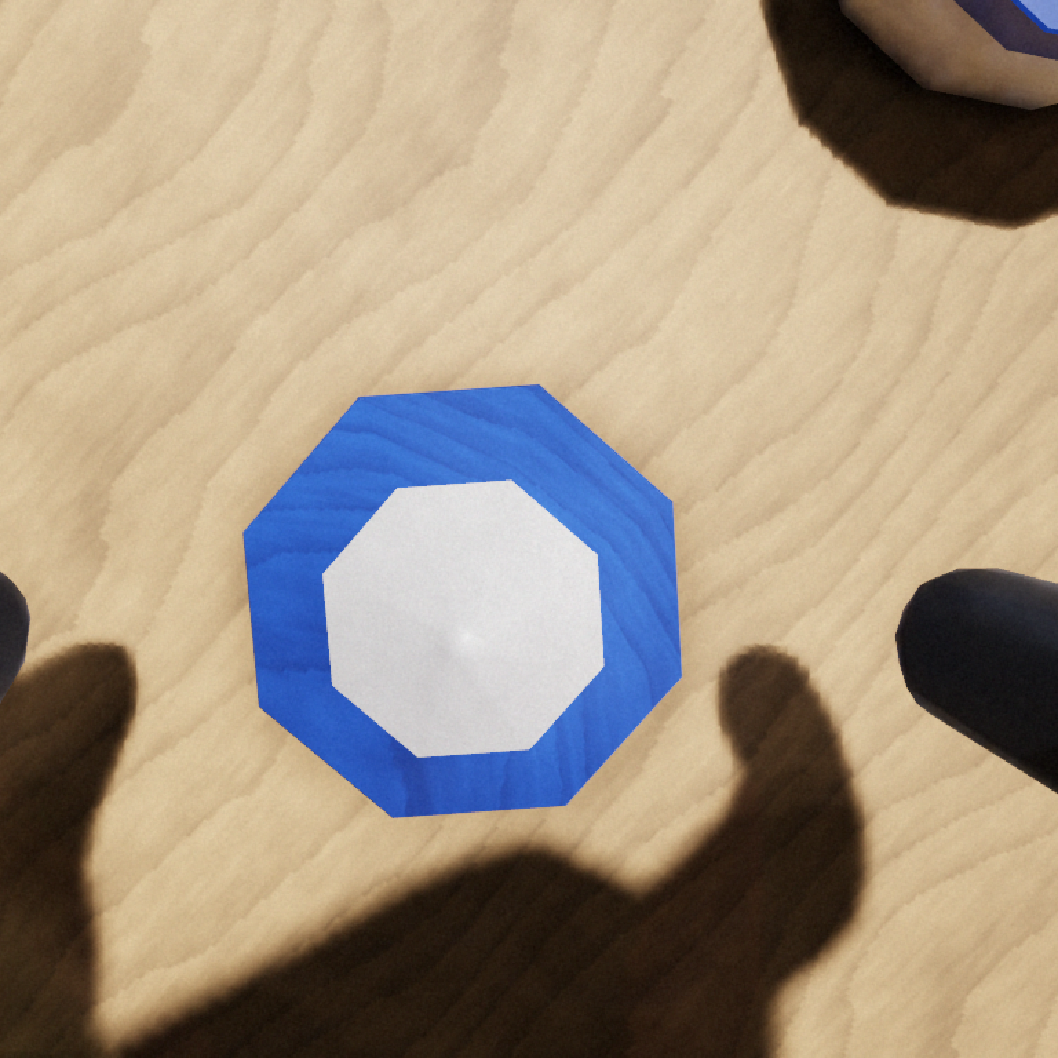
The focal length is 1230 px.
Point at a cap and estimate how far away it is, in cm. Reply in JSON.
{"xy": [482, 626], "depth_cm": 9.3}
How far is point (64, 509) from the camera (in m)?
0.129
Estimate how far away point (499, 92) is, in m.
0.124
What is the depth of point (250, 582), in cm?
10.8
